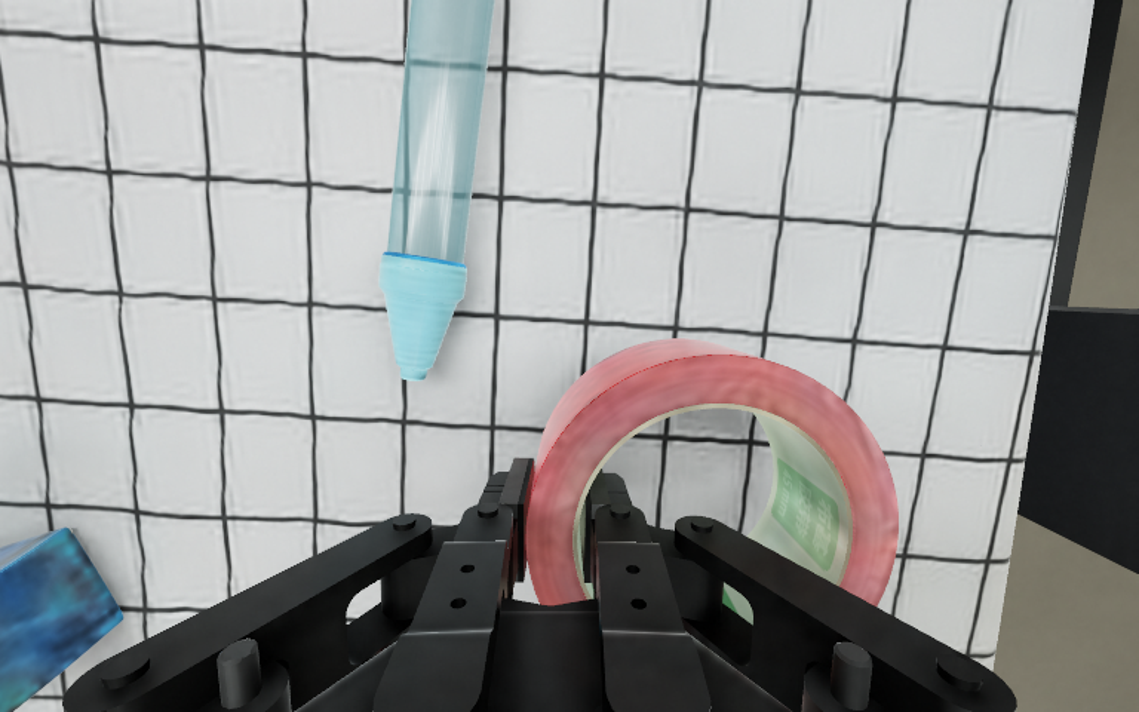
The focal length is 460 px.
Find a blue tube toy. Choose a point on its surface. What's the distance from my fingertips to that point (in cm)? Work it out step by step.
Where the fingertips would meet: at (556, 494), depth ≈ 14.9 cm
Blue tube toy: at (420, 312), depth ≈ 16.0 cm
Ahead = object depth - fingertip depth = 16.0 - 14.9 = 1.1 cm
Right of the fingertips ≈ -4.8 cm
Down from the fingertips ≈ -6.1 cm
Straight-line distance = sqrt(ahead^2 + right^2 + down^2) = sqrt(1.1^2 + (-4.8)^2 + (-6.1)^2) = 7.8 cm
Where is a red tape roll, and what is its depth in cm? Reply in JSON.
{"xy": [814, 432], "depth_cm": 11.9}
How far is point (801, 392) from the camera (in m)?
0.117
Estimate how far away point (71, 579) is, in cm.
19.3
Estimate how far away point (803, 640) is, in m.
0.078
